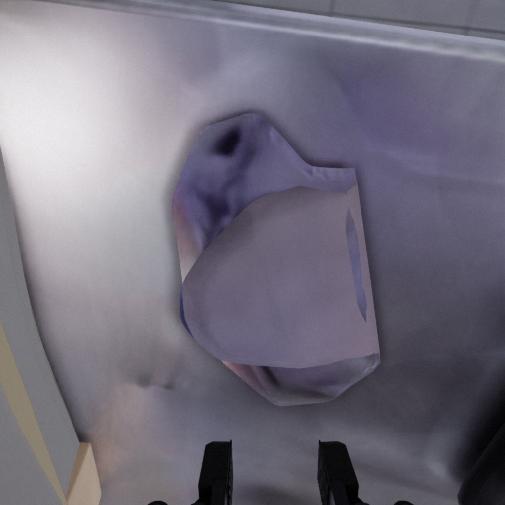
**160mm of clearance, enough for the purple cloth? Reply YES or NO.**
YES

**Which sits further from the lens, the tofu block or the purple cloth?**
The tofu block is the more distant one.

